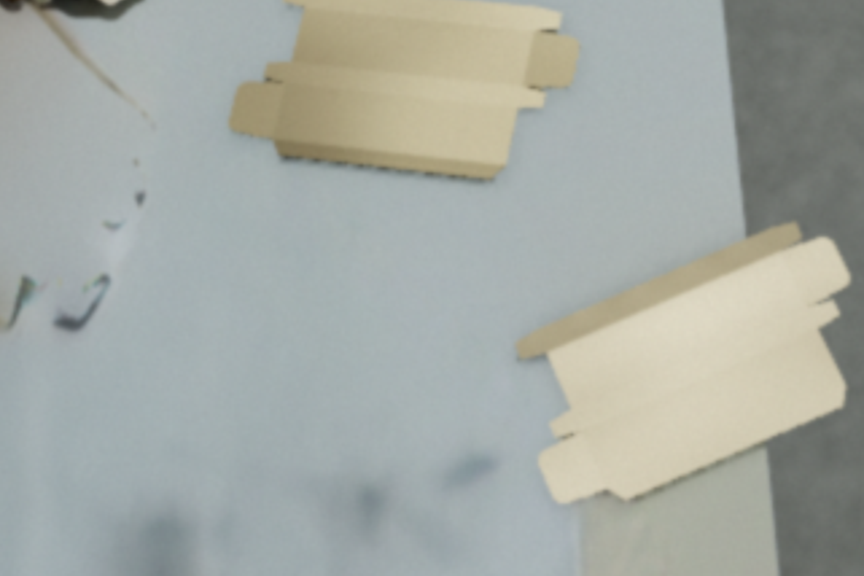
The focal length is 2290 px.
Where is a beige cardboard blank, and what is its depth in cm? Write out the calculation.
Pixel: (668, 362)
Edges: (551, 427), (836, 304)
Size in the image = sqrt((836 - 551)**2 + (427 - 304)**2) = 310 px
Real size ~ 12.4 cm
Depth = focal length * real size / size in the image = 2290 * 12.4 / 310 = 91.6 cm
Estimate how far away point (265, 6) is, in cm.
99.7
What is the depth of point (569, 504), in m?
0.90
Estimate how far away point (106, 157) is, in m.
0.98
